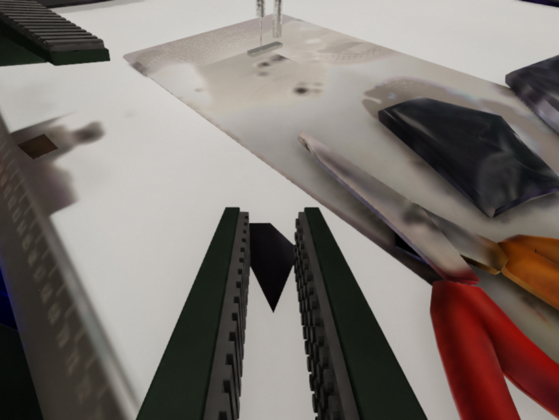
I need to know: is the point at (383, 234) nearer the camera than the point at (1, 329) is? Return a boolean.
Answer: true
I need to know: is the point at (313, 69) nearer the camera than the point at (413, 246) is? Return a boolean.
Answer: false
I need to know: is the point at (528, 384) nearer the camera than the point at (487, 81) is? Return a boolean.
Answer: true
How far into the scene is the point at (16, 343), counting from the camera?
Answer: 50.3 centimetres
